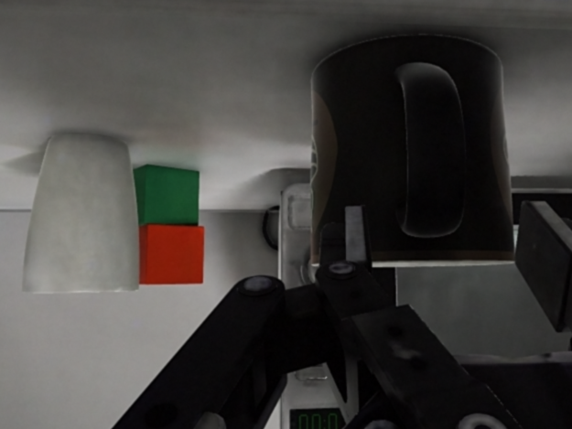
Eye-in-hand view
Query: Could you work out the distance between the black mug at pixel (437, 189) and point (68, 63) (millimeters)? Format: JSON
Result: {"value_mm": 177}
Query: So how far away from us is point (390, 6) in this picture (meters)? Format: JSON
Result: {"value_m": 0.192}
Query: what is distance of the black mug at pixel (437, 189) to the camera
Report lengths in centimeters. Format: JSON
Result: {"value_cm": 16.0}
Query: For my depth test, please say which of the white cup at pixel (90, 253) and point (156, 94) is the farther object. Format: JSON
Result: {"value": "white cup at pixel (90, 253)"}
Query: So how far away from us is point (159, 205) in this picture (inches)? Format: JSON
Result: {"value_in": 18.1}
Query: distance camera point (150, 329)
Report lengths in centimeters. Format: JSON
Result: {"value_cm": 74.3}
